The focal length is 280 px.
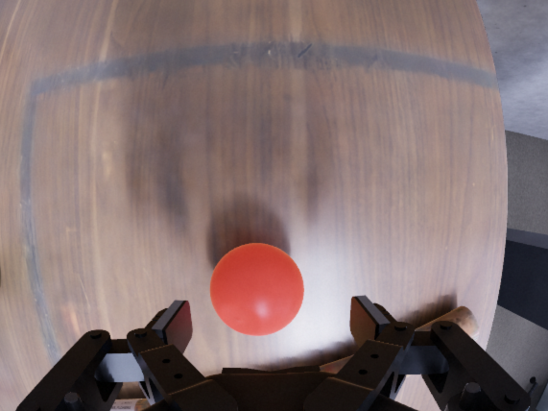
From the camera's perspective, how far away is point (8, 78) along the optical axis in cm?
19.2

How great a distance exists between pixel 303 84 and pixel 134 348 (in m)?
0.203

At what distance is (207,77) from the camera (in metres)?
0.203

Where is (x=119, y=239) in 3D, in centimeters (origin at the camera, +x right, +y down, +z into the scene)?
(-12.7, 2.8, 20.8)

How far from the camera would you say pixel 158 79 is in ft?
0.662

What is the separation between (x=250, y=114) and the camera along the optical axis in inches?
8.13

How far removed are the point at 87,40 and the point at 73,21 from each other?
4.1 centimetres

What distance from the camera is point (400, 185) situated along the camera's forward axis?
8.42 inches

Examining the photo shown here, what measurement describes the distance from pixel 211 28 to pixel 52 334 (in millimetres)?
335

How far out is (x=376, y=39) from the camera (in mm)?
206

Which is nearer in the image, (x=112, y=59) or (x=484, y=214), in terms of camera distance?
(x=112, y=59)

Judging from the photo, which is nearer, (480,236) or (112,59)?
(112,59)

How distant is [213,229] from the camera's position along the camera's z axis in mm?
210

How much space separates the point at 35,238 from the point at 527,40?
894 millimetres

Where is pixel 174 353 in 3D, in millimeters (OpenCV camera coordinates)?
(-31, 46, 76)

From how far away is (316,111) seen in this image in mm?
208

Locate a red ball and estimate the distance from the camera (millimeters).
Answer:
(243, 284), 154 millimeters
